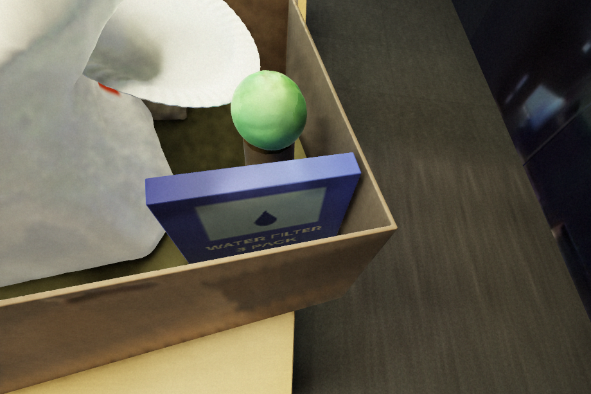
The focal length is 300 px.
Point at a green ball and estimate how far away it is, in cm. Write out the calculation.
Position in the image: (264, 107)
Endpoints: (235, 127), (301, 94)
Size in pixels = √((301 − 235)² + (127 − 94)²) = 74 px
Physical size ≈ 7.4 cm
Distance = focal length × physical size / size in pixels = 300 × 7.4 / 74 = 30.0 cm
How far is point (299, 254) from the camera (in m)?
0.26
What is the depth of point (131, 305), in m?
0.26
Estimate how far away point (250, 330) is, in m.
0.46
